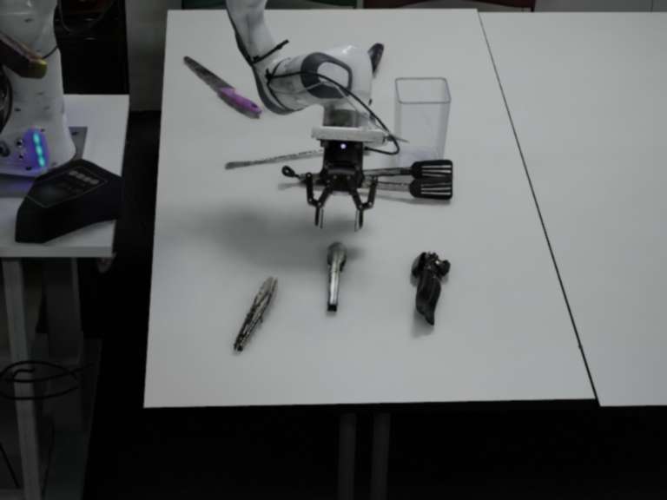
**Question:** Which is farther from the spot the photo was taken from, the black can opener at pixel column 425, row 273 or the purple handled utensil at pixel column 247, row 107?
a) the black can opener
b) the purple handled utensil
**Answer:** b

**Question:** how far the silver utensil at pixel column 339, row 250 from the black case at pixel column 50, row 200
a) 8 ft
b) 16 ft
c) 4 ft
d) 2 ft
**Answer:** d

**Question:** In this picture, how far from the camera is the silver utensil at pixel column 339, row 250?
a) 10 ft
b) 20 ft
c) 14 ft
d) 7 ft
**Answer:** a

